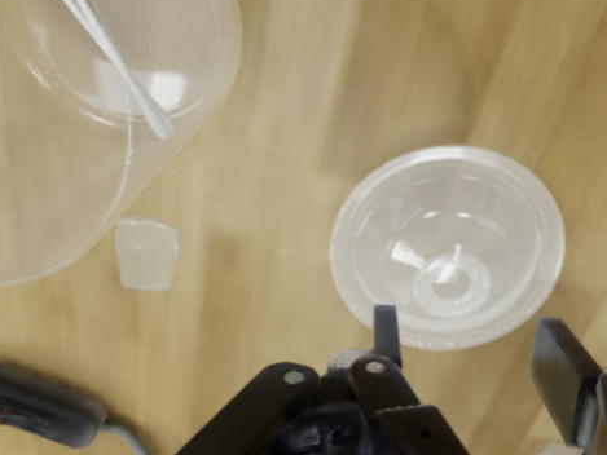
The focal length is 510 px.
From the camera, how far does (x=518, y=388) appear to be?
0.24m

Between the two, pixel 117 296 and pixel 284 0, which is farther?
pixel 117 296

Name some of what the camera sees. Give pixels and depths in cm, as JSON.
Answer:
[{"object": "power cord", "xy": [12, 402], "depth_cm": 26.0}, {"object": "clear plastic lid", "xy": [444, 235], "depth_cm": 18.1}]

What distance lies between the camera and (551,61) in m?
0.17

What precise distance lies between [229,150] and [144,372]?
0.420 feet

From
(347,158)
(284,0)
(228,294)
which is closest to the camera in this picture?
(284,0)

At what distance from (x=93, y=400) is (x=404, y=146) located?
0.662 ft

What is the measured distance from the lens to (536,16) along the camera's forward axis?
0.540 ft

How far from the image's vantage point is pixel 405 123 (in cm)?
18.8

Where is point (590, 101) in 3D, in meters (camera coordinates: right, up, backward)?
(0.103, 0.045, -0.174)

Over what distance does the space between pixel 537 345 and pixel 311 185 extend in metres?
0.10

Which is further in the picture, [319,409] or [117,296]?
[117,296]

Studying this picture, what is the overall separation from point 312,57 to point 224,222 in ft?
0.25

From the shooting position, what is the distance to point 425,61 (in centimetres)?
17.7

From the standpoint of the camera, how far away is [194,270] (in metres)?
0.23

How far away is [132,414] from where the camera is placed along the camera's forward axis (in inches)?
10.96

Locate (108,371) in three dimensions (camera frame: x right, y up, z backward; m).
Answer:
(-0.095, -0.071, -0.266)

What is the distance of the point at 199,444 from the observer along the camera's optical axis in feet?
0.30
